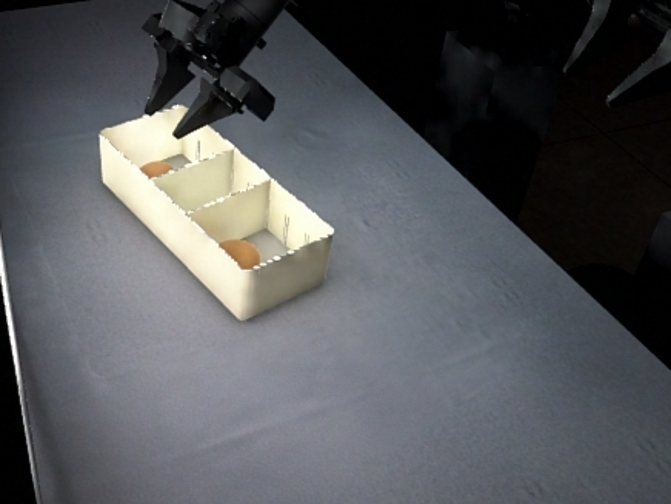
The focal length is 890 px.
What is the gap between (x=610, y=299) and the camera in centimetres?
178.4

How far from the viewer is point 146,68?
4.098 feet

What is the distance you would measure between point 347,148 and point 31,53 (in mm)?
481

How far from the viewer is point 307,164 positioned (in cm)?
111.7

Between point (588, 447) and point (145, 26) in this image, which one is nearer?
point (588, 447)

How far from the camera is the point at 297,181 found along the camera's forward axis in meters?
1.09

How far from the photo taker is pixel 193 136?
1.06m

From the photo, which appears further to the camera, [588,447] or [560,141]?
[560,141]

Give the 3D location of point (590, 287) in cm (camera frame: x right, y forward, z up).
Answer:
(50.6, 180.5, -7.0)

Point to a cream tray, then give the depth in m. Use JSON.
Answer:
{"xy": [294, 267], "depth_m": 0.895}

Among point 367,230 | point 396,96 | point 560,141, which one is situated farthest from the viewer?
point 560,141

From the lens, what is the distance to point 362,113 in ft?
4.02

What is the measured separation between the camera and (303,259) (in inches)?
35.37

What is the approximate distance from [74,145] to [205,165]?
0.21m

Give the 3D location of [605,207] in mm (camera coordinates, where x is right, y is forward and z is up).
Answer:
(728, 2450, 121)

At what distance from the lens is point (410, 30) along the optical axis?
2316mm

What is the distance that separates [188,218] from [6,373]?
1.532ft

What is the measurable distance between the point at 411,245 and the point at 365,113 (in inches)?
11.08
